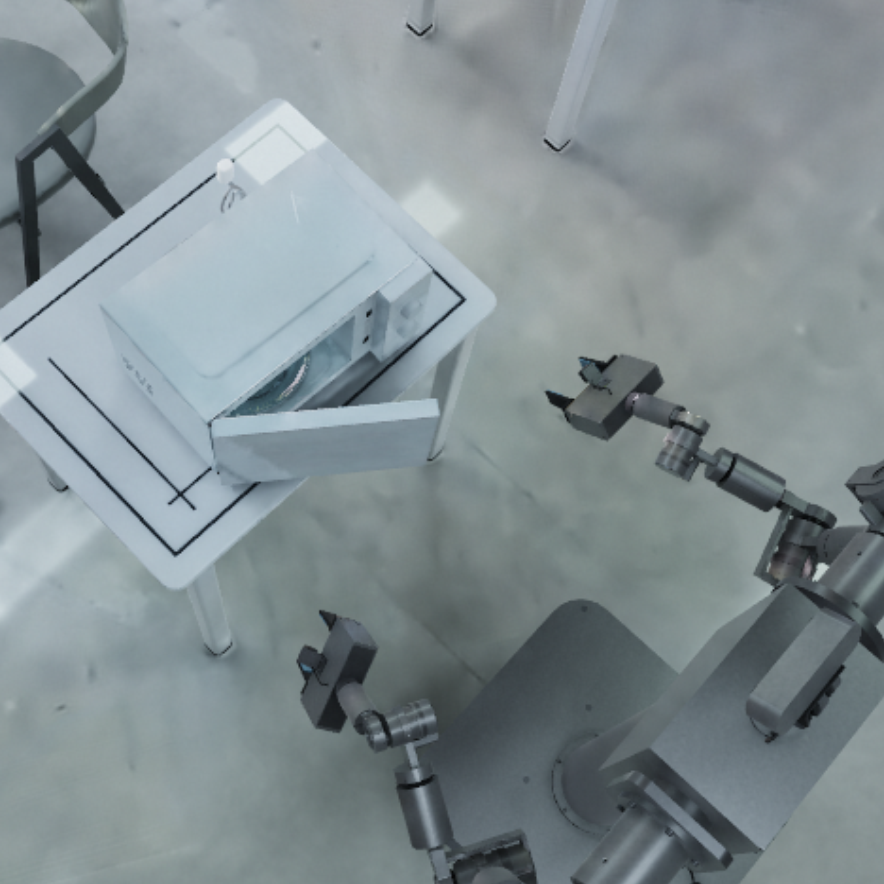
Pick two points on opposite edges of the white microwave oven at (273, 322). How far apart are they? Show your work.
True size ≈ 53.2 cm
Endpoints: (189, 236), (414, 466)
Size in pixels = sqrt((414 - 189)^2 + (466 - 236)^2) = 322 px
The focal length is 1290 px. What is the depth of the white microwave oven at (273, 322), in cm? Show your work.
Distance = focal length * true size / size in pixels = 1290 * 53.2 / 322 = 213.1 cm
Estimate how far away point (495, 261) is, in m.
3.28
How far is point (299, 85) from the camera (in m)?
3.40
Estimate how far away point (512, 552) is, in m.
3.04
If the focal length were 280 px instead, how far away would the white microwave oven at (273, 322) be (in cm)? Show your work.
Distance = focal length * true size / size in pixels = 280 * 53.2 / 322 = 46.3 cm
